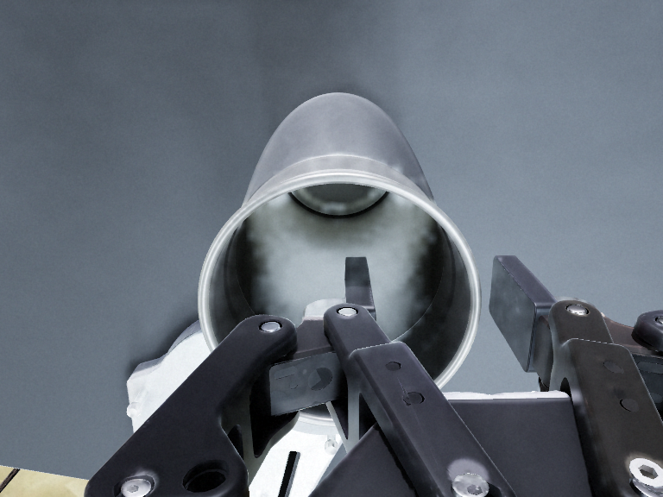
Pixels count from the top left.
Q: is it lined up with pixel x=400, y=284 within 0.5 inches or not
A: no
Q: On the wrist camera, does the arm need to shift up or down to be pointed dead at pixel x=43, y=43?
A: up
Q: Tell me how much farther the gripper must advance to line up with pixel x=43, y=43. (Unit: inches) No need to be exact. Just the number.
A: 8
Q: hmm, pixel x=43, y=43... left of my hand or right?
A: left
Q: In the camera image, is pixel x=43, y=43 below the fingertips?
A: no
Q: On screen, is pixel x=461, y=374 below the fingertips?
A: yes
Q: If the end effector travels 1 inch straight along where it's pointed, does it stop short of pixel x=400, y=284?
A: yes
